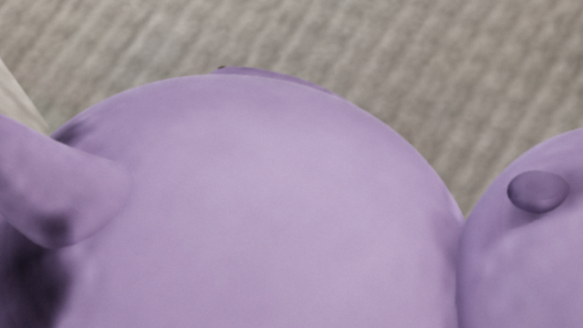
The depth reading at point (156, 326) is 62 cm.
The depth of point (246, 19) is 79 cm.
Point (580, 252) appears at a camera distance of 62 cm.
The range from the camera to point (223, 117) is 65 cm.
